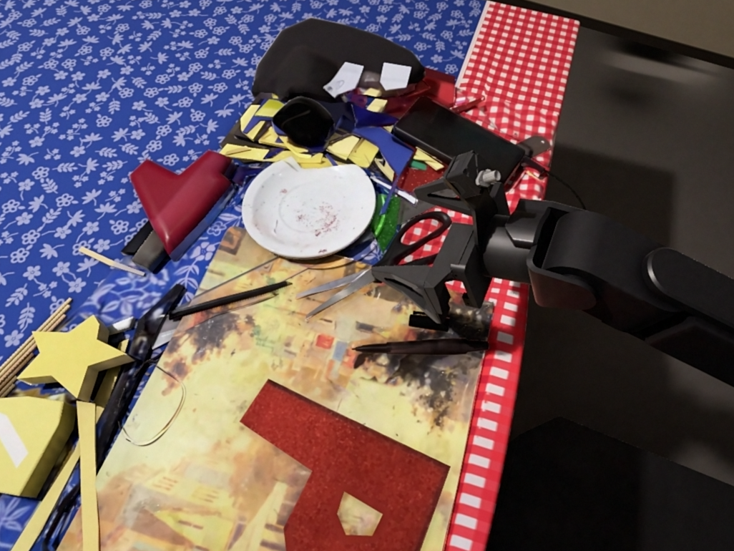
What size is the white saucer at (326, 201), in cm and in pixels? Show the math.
Actual size: about 15.2 cm
Edge pixels: (243, 201), (372, 217)
Apparent size = sqrt((372 - 243)^2 + (217 - 201)^2) = 130 px
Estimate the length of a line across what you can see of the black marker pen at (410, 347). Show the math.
Actual size: about 13.9 cm
Edge pixels: (352, 349), (488, 345)
Apparent size = sqrt((488 - 352)^2 + (349 - 345)^2) = 136 px
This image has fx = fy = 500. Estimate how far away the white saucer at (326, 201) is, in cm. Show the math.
Depth = focal length * actual size / apparent size = 500 * 15.2 / 130 = 58.5 cm
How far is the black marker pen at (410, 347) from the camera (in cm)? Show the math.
Depth = focal length * actual size / apparent size = 500 * 13.9 / 136 = 51.1 cm
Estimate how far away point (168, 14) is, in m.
0.77
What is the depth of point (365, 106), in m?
0.69
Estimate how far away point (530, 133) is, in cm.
68.3
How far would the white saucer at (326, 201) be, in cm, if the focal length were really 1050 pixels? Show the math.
Depth = focal length * actual size / apparent size = 1050 * 15.2 / 130 = 122.8 cm
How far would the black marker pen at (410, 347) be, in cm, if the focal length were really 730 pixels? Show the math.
Depth = focal length * actual size / apparent size = 730 * 13.9 / 136 = 74.6 cm
